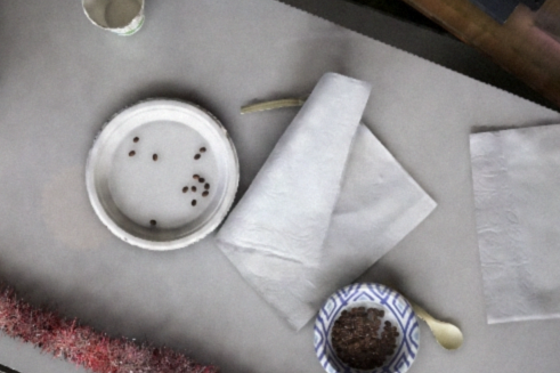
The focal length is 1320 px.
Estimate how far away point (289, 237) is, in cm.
191.2
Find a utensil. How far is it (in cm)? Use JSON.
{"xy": [260, 107], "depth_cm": 193.1}
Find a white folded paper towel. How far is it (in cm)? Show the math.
Position in the image: (305, 226)
Edges: (240, 272), (379, 141)
Apparent span = sqrt((379 - 240)^2 + (272 - 141)^2) = 191 px
Real span: about 27.8 cm
Distance = focal length * real span / apparent span = 1320 * 27.8 / 191 = 192.1 cm
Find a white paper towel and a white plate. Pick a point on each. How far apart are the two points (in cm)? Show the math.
White paper towel: at (551, 249), depth: about 191.3 cm
White plate: at (116, 194), depth: about 193.8 cm
Difference across the image: about 63.9 cm
Depth difference = 193.8 - 191.3 = 2.5 cm
Total distance = sqrt(difference across the image^2 + depth difference^2) = sqrt(63.9^2 + 2.5^2) = 63.9 cm
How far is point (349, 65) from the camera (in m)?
1.938
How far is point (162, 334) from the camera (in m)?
1.928
